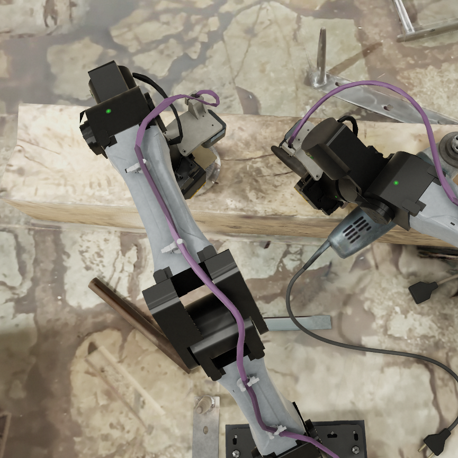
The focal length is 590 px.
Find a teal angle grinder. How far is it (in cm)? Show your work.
Pixel: (362, 231)
Edge pixels: (335, 227), (355, 253)
Span in the image = √((355 − 335)² + (253 − 227)²) = 33 px
Physical span ≈ 4.9 cm
Depth = focal length × physical span / span in the image = 590 × 4.9 / 33 = 87.6 cm
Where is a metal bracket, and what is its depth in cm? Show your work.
Pixel: (202, 415)
Edge pixels: (192, 435), (219, 435)
Span in the image = 219 − 192 = 27 px
Physical span ≈ 4.5 cm
Depth = focal length × physical span / span in the image = 590 × 4.5 / 27 = 98.3 cm
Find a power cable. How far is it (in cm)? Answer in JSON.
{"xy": [420, 294], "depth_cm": 105.1}
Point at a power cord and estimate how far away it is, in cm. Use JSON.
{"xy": [436, 446], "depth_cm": 98.0}
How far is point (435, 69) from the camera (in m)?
1.193
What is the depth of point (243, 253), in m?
1.106
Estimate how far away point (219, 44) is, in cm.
124.1
